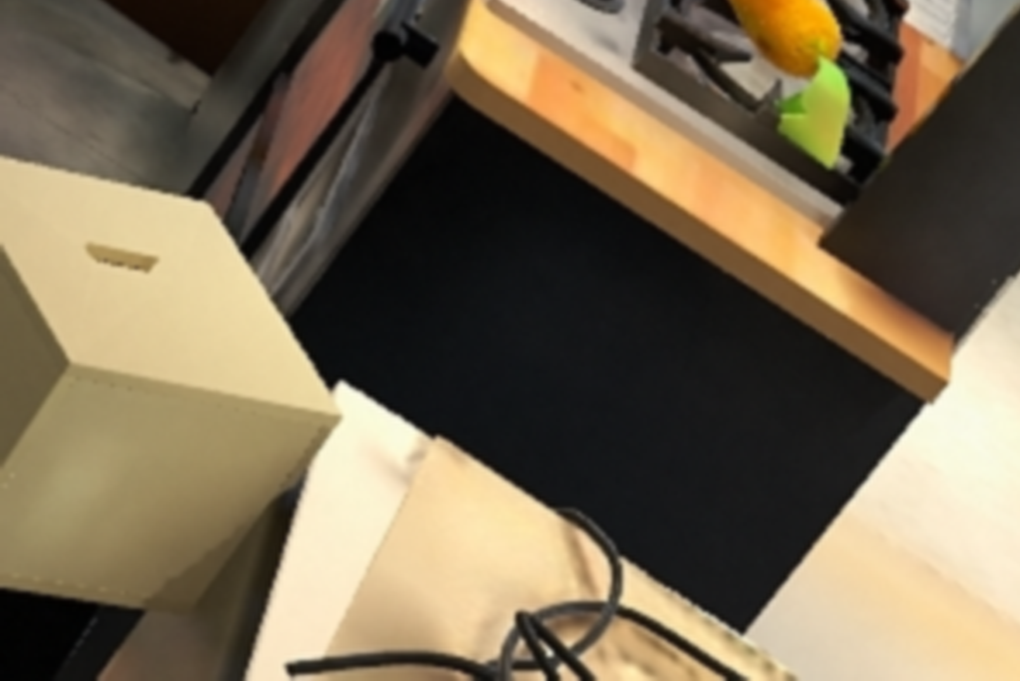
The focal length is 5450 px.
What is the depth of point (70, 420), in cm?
209.5
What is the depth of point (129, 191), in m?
2.224
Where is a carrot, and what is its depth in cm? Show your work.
Location: (793, 29)
Edge pixels: (764, 58), (839, 26)
Apparent size = √((839 − 764)² + (58 − 26)²) = 82 px
Actual size ≈ 4.0 cm
Distance = focal length × actual size ÷ apparent size = 5450 × 4.0 ÷ 82 = 265.9 cm
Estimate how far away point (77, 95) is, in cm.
360.2
